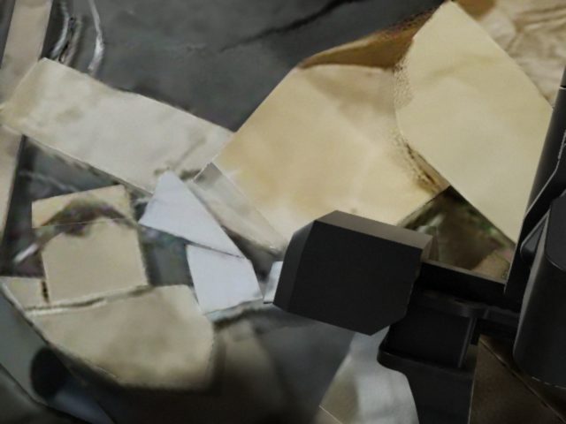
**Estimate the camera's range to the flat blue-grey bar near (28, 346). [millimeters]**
~440 millimetres.

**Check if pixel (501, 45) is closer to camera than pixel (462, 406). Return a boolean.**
False

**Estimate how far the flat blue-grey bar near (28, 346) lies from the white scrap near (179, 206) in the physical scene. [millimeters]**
~79 millimetres.

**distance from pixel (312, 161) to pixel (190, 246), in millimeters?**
~62 millimetres.

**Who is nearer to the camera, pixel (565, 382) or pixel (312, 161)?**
Pixel (565, 382).

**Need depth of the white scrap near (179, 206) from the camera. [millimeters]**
~463 millimetres.

